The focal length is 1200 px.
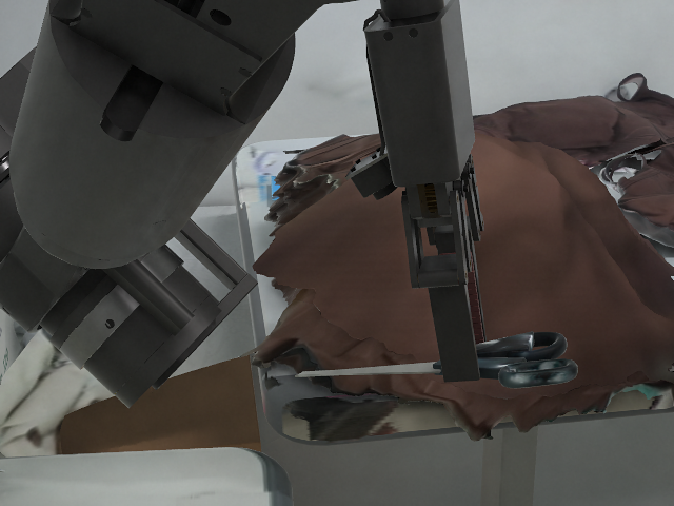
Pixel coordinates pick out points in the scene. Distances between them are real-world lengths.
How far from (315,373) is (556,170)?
298 mm

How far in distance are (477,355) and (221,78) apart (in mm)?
482

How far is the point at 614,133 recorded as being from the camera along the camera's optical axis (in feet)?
4.21

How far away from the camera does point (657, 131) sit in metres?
1.30

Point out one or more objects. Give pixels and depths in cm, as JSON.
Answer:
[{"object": "black handled scissors", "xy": [536, 368], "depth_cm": 75.3}]

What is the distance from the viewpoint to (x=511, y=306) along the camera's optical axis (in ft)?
2.92

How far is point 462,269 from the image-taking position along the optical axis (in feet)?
2.31

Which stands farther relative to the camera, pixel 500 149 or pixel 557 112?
pixel 557 112

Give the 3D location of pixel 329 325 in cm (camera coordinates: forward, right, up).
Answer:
(93.6, -0.6, -5.6)

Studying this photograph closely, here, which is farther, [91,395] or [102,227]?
[91,395]

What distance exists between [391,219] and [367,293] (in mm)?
61

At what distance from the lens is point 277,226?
1.09 meters

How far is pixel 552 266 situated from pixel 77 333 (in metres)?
0.46

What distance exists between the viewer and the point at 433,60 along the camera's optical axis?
66.7 cm

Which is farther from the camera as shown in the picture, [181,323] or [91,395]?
[91,395]

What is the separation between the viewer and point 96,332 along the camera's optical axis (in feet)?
1.74

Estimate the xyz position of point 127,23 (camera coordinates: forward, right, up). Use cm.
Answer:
(32.2, -5.6, 6.2)

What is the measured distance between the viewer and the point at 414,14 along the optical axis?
0.69 meters
